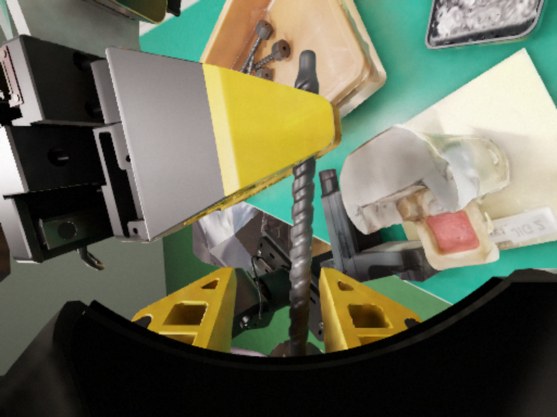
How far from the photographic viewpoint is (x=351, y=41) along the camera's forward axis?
266 mm

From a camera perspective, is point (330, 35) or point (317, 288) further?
point (317, 288)

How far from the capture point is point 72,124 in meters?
0.093

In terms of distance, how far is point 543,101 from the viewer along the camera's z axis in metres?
0.213

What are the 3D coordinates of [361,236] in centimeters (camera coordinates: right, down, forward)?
(9.6, 3.2, 32.0)

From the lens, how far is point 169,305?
89 mm

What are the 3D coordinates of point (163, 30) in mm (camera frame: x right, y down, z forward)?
(-321, -497, 774)

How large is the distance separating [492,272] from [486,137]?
4.92 inches

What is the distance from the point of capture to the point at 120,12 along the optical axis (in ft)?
0.371

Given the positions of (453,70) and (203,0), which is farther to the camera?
(203,0)

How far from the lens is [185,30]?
672mm

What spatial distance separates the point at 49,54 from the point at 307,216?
9.5cm

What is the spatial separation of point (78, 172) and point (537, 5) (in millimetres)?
311

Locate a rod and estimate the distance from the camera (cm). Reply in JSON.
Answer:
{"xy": [299, 190], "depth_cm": 10.0}

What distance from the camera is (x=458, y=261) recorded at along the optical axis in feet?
0.685

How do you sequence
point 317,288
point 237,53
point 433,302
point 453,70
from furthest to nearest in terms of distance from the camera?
point 433,302 > point 237,53 > point 317,288 > point 453,70

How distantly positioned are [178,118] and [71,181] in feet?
0.146

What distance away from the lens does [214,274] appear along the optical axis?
0.105m
